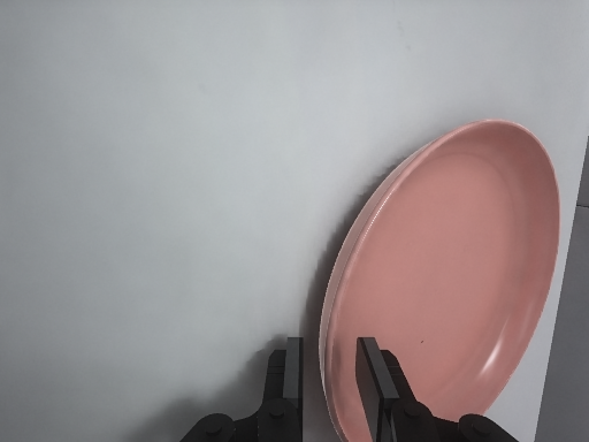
- the surface at (526, 248) depth value: 0.254 m
- jaw tips to the surface at (327, 79) forward along the gripper's axis: 0.032 m
- jaw tips to the surface at (412, 98) forward along the gripper's axis: 0.060 m
- gripper-frame up/down to the surface at (412, 98): 0.108 m up
- fingertip-to-surface at (526, 248) lateral offset: 0.150 m right
